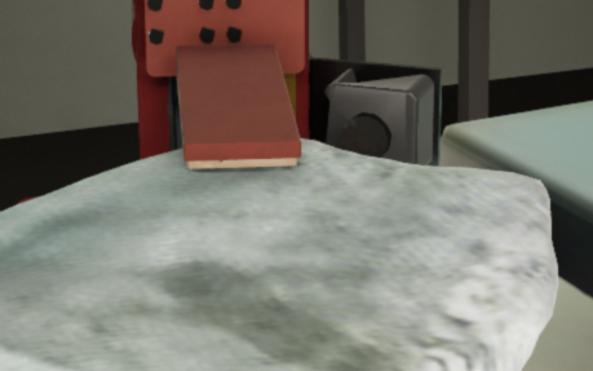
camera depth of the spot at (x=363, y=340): 0.271 m
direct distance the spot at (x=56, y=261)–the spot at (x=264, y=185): 0.050 m
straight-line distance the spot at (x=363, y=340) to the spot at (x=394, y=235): 0.042 m
